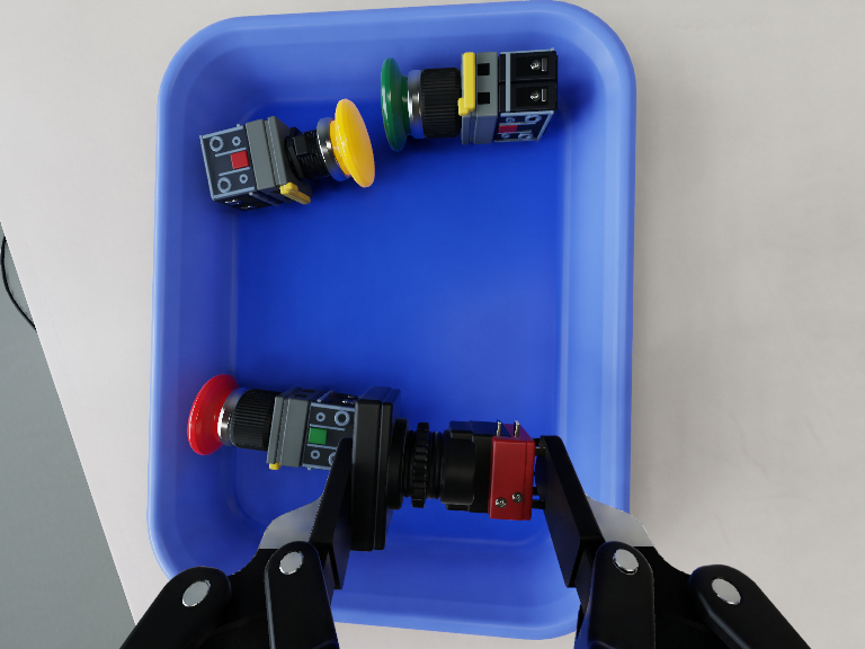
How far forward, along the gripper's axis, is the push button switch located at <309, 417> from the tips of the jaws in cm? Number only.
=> 3.6
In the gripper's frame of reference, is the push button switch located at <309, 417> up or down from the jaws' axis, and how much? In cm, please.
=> down 1.8
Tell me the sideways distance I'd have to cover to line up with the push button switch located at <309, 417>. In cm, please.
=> left 6.3
